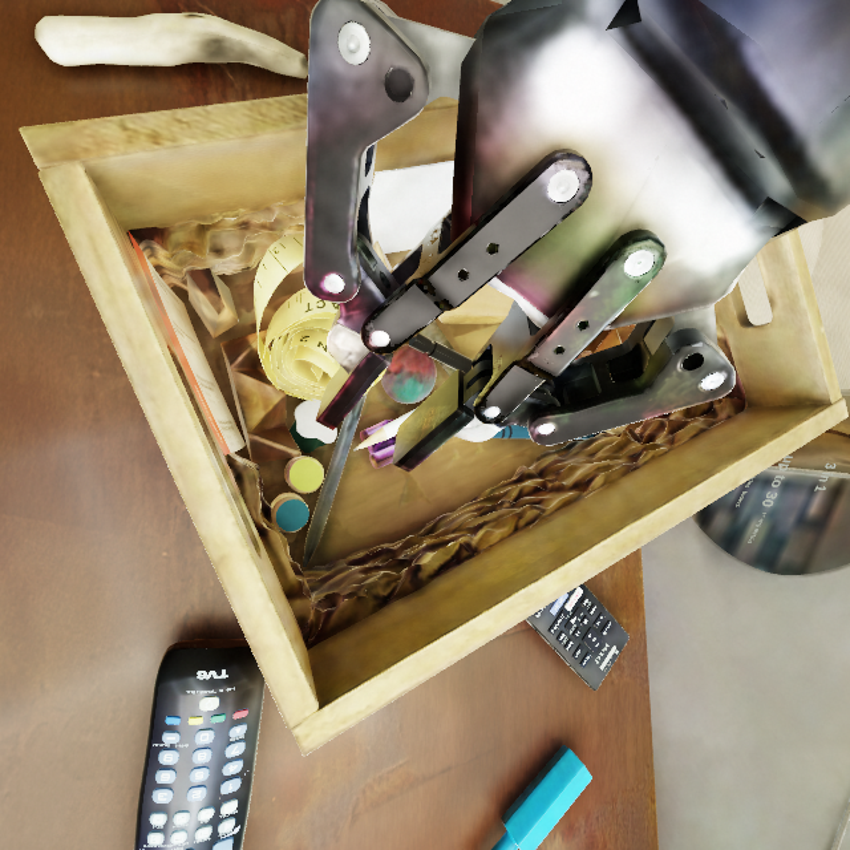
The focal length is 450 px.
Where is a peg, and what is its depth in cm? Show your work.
Position in the image: (311, 478)
Edges: (284, 474), (323, 474)
Size in the image = 323 - 284 = 39 px
Physical size ≈ 1.9 cm
Depth = focal length · physical size / size in the image = 450 · 1.9 / 39 = 21.9 cm
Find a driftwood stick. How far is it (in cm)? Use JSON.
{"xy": [110, 39], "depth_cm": 21.5}
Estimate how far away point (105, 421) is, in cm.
22.2
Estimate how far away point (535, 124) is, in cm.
9.0
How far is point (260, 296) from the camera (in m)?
0.192
